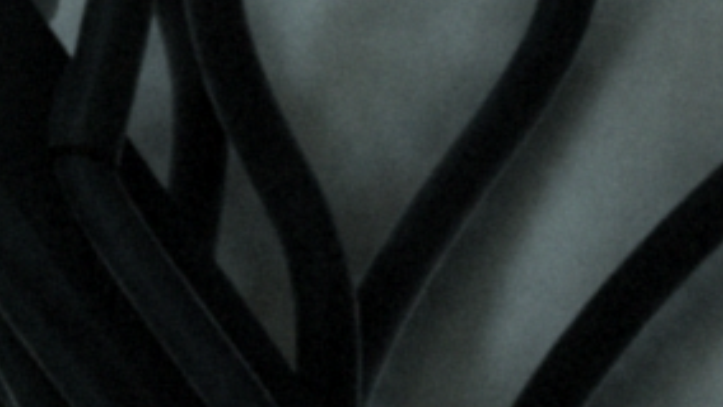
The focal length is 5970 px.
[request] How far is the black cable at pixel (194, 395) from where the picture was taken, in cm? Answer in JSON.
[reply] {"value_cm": 49.2}
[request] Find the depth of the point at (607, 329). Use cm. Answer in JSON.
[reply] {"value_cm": 55.7}
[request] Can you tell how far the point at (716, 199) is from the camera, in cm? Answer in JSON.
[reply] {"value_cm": 57.0}
